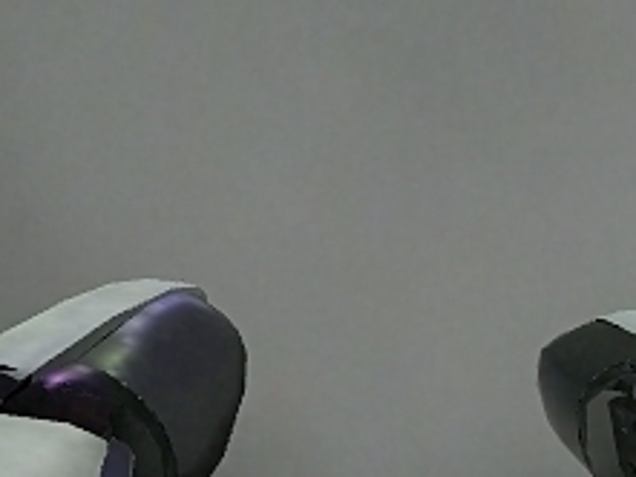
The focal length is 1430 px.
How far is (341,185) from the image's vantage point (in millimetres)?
324

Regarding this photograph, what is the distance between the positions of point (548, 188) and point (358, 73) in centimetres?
5.1

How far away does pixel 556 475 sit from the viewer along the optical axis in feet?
1.002

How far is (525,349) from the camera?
1.019 feet

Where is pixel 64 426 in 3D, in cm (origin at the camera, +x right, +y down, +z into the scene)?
(-2.5, 1.9, 14.6)

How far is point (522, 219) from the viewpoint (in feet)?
1.033

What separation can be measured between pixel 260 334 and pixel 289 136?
46mm

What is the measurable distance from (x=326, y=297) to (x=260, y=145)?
0.127 feet

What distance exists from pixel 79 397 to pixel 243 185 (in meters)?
0.175

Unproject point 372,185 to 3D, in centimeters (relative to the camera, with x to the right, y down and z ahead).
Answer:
(1.2, -1.2, 32.3)

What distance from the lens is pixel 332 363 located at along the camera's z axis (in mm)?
319

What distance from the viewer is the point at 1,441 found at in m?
0.140

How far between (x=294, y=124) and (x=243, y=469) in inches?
3.10

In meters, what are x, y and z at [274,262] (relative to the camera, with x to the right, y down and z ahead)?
(-0.010, 0.006, 0.325)

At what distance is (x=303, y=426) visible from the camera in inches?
12.52

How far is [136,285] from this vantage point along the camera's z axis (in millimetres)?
186

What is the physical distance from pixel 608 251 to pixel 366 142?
0.196 feet

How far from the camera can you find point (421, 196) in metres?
0.320
